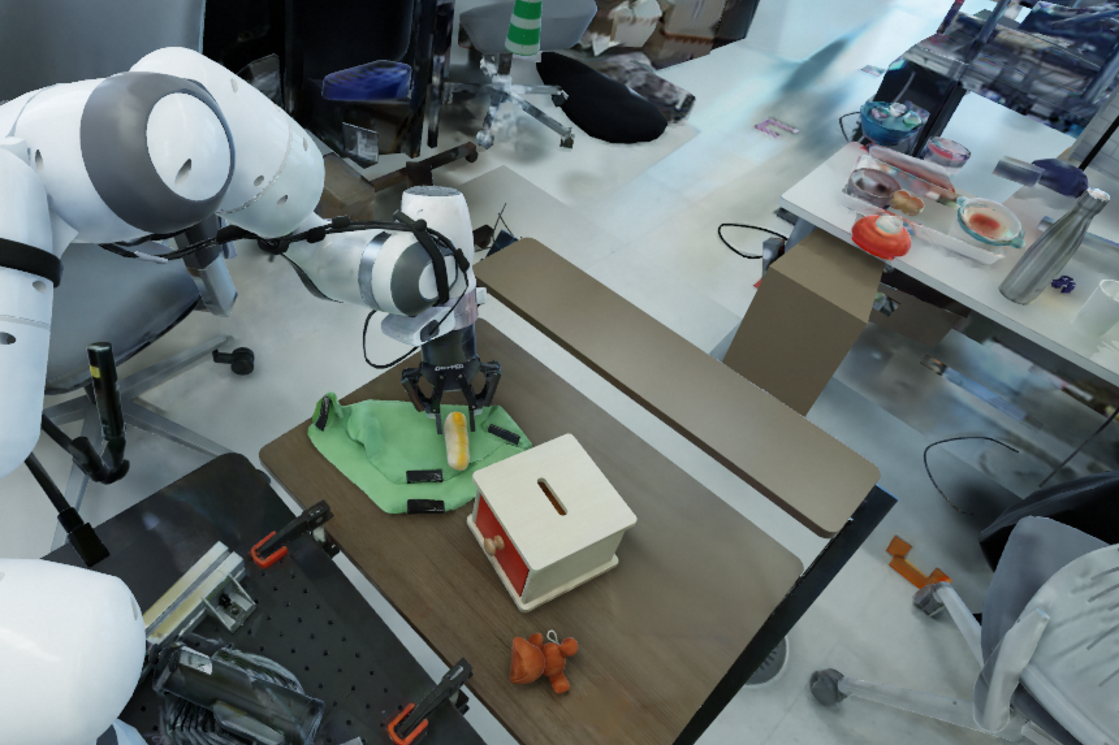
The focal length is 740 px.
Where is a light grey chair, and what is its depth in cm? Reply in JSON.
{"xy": [1083, 629], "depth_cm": 109.8}
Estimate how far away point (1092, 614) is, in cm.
108.5
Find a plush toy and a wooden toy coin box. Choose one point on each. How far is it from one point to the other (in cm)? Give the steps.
Plush toy: at (545, 662), depth ≈ 84.8 cm
Wooden toy coin box: at (513, 527), depth ≈ 86.9 cm
Gap across the image ≈ 15.4 cm
Depth gap = 86.9 - 84.8 = 2.1 cm
Distance = √(gap across the image² + depth gap²) = √(15.4² + 2.1²) = 15.5 cm
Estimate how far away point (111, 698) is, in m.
0.414
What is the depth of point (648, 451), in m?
1.108
